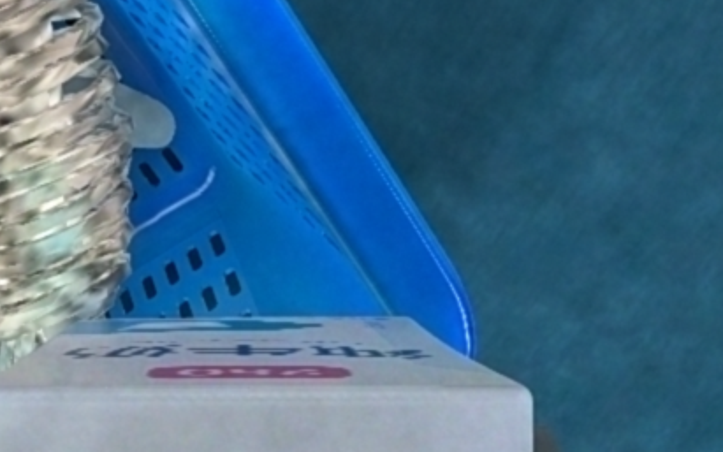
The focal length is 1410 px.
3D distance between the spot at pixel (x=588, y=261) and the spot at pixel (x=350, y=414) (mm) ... 278
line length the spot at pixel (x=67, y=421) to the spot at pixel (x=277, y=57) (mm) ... 125
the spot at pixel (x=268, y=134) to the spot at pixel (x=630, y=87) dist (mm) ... 158
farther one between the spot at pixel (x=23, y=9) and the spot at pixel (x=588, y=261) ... spot at pixel (x=588, y=261)
